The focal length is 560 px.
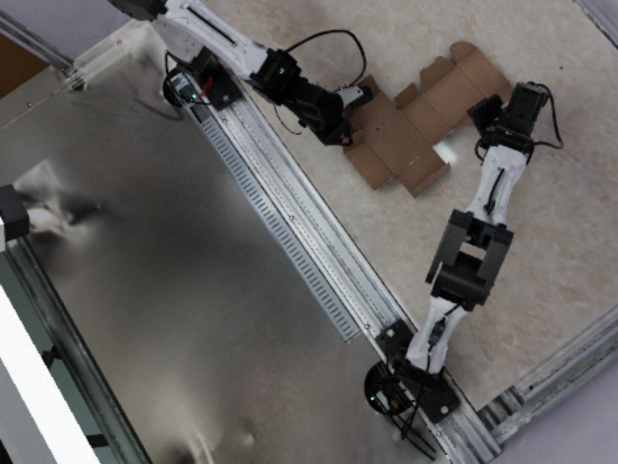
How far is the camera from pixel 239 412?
1182 millimetres

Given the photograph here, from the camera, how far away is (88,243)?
4.262ft

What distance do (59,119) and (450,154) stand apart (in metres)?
0.894

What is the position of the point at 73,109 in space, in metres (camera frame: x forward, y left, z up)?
(1.351, 0.530, 0.288)

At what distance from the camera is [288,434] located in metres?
1.156

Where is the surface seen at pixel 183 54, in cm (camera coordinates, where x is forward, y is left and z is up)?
(110.7, 23.7, 34.9)

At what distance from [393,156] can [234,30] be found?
0.432 metres

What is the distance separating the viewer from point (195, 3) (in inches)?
34.77

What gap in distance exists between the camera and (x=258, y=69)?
95.7 cm

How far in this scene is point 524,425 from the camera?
1104 millimetres

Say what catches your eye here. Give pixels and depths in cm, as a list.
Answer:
- brown cardboard box (388, 160): 118.2 cm

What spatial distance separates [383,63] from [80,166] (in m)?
0.719

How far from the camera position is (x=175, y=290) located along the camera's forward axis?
1.243 m

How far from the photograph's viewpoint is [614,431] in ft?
2.594
